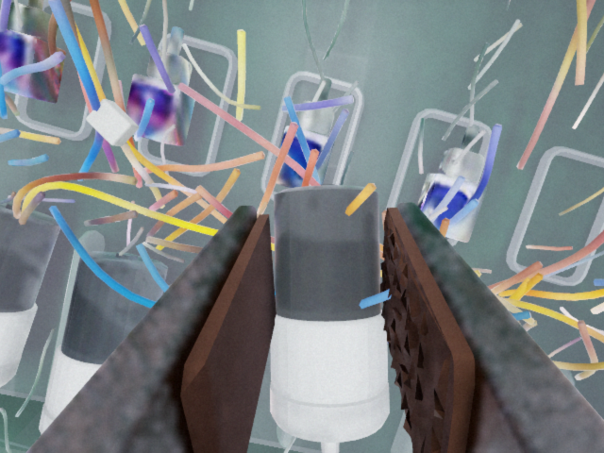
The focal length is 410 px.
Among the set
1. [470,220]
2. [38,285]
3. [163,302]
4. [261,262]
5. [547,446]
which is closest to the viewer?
[547,446]

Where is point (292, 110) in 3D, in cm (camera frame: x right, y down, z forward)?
(-0.2, -2.6, 9.1)

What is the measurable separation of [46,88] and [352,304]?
3.92 inches

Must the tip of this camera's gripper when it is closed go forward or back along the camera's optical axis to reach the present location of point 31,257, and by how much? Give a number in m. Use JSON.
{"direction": "forward", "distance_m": 0.033}

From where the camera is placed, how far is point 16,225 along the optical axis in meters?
0.116

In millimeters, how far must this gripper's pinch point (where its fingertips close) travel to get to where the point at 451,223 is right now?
34

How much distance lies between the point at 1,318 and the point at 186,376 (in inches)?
4.22

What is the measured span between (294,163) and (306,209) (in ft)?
0.039

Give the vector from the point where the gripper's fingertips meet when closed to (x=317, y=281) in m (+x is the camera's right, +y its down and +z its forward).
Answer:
(-0.002, 0.003, -0.004)

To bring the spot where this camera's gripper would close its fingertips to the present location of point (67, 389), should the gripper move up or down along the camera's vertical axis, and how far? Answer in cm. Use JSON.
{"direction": "down", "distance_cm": 3.5}

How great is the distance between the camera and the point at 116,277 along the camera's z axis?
0.112 m

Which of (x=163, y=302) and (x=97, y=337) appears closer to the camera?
(x=163, y=302)

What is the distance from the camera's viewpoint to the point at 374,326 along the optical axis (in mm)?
85

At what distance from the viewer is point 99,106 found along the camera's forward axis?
3.04 inches

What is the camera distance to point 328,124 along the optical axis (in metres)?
0.104

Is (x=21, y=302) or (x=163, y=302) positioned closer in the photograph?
(x=163, y=302)

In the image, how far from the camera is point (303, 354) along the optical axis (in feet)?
0.271

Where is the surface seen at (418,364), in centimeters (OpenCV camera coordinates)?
(1.4, 1.7, 5.0)

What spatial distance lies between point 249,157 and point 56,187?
0.048m

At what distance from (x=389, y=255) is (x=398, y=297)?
0.039 feet

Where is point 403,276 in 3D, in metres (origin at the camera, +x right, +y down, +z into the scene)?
(0.015, 0.007, 0.060)

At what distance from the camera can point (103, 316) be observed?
0.111 meters

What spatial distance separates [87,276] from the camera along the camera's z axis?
112 millimetres

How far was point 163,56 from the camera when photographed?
0.100 metres

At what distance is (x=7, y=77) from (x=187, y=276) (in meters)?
0.081

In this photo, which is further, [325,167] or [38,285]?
[38,285]

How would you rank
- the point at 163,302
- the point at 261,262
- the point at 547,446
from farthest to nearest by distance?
the point at 261,262, the point at 163,302, the point at 547,446
